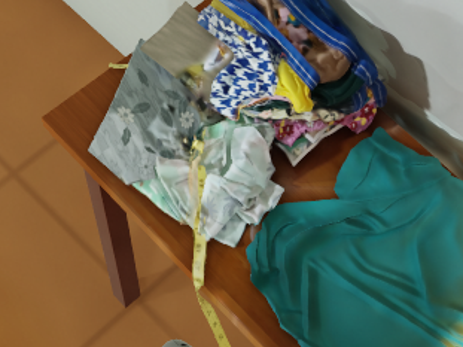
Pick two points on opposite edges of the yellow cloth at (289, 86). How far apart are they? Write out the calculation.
True size ≈ 7.8 cm
Endpoints: (278, 72), (308, 111)
Size in pixels = √((308 - 278)² + (111 - 72)²) = 49 px
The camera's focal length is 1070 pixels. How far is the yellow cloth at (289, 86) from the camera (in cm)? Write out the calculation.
Depth = focal length · true size / size in pixels = 1070 · 7.8 / 49 = 170.3 cm
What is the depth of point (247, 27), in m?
1.723
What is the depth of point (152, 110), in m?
1.745
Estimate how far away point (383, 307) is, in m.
1.623
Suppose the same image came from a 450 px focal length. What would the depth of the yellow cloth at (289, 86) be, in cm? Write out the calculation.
Depth = focal length · true size / size in pixels = 450 · 7.8 / 49 = 71.6 cm
